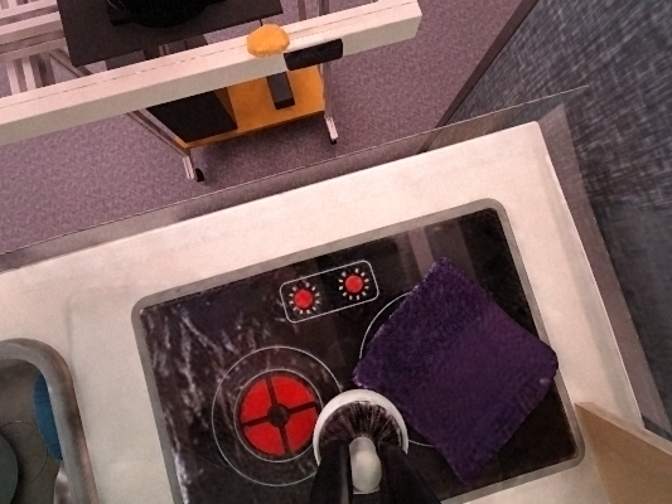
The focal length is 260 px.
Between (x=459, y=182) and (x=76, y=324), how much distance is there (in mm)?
296

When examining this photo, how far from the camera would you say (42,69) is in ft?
0.78

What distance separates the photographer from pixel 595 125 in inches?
9.09

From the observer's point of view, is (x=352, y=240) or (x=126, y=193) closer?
(x=352, y=240)

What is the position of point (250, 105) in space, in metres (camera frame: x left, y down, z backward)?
(0.249, -0.435, -0.778)

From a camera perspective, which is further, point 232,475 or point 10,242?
point 10,242

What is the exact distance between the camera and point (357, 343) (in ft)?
0.60

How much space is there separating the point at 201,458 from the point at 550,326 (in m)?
0.26

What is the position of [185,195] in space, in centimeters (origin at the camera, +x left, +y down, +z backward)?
(47.7, -18.1, -84.9)

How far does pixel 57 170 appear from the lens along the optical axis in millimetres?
857

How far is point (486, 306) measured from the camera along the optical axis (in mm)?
177

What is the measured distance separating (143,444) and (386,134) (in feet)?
2.98

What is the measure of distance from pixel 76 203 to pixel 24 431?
2.856ft

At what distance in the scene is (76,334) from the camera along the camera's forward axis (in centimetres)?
18.8

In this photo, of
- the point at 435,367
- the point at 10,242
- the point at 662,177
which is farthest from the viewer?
the point at 10,242

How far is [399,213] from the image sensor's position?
19.4 cm

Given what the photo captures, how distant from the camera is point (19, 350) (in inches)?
7.17
